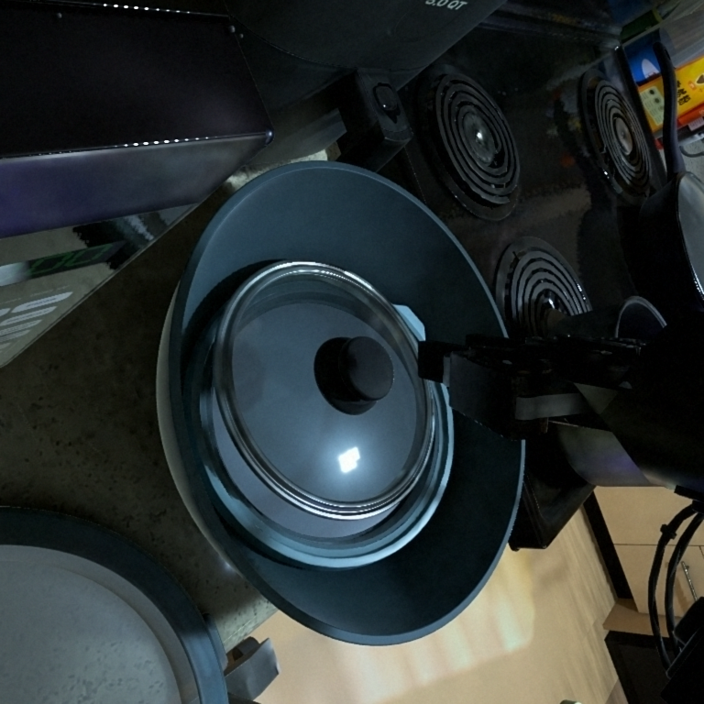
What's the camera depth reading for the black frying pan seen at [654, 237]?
roughly 870 millimeters

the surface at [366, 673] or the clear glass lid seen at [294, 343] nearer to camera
the clear glass lid seen at [294, 343]

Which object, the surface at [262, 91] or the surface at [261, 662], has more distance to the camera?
the surface at [261, 662]

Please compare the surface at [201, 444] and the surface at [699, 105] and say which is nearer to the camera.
the surface at [201, 444]

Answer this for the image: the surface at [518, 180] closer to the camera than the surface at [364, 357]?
no

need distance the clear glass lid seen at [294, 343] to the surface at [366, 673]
roughly 1397 millimeters

